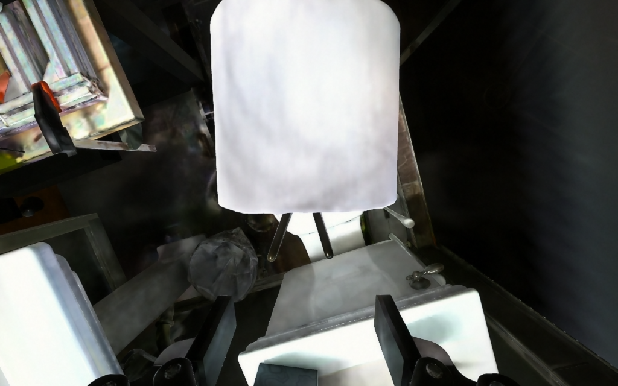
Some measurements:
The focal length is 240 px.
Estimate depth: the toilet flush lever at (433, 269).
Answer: 527mm
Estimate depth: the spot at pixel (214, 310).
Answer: 116mm
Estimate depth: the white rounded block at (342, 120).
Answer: 123mm
